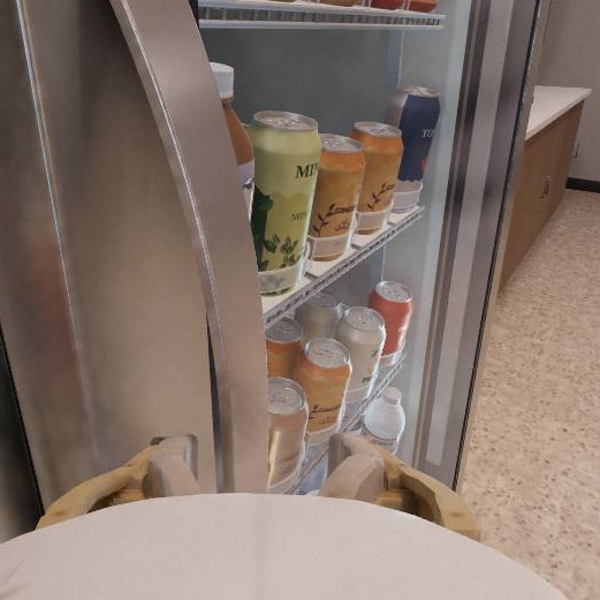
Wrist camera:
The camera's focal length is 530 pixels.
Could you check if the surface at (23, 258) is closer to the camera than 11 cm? no
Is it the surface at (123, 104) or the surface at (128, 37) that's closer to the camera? Looks like the surface at (128, 37).
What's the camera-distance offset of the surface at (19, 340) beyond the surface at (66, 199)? by 4.5 cm
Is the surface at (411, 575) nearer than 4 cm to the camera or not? no
